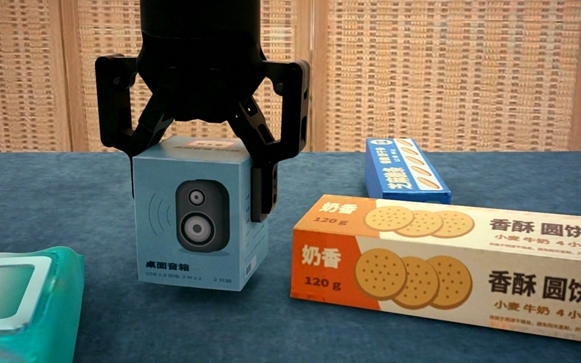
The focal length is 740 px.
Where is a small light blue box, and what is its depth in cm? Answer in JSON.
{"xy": [194, 211], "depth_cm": 46.2}
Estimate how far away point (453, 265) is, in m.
0.451
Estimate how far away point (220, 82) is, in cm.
45.2
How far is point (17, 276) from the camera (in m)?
0.452
